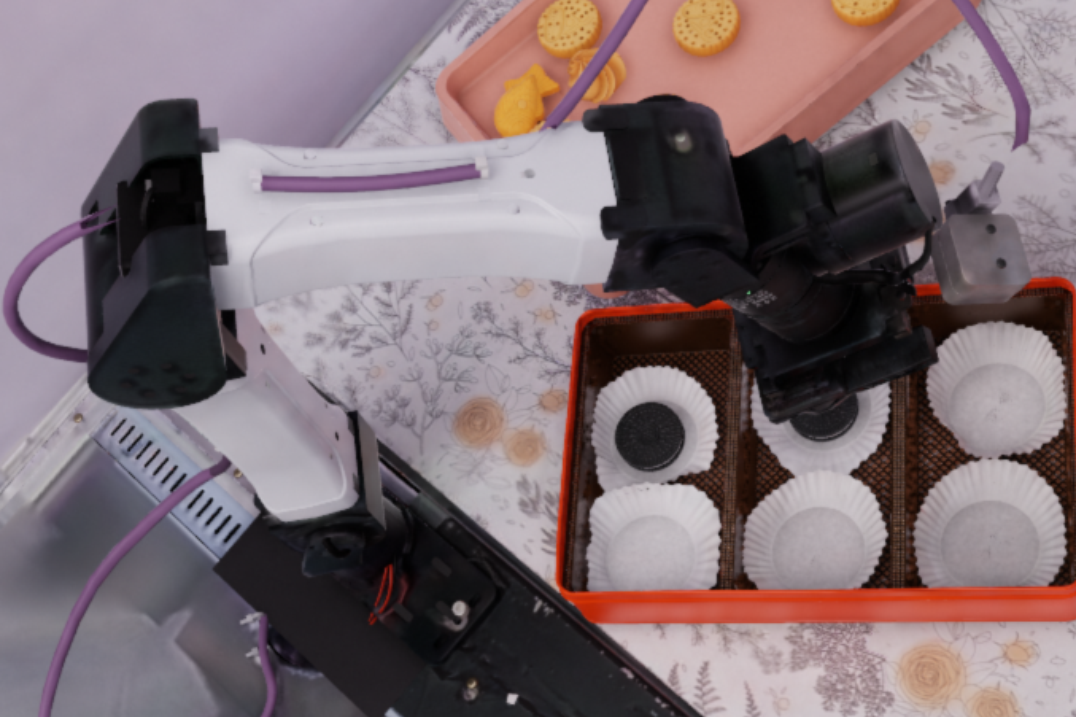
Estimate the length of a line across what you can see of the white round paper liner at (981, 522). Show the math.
Physical size: about 8.9 cm
Edge pixels: (913, 523), (1064, 521)
Apparent size = sqrt((1064 - 913)^2 + (523 - 521)^2) = 151 px
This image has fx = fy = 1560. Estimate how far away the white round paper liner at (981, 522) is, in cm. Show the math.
Depth = focal length * physical size / apparent size = 1560 * 8.9 / 151 = 91.9 cm
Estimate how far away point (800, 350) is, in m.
0.858
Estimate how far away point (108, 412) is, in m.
1.208
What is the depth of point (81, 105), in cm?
109.4
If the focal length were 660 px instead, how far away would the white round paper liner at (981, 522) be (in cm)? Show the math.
Depth = focal length * physical size / apparent size = 660 * 8.9 / 151 = 38.9 cm
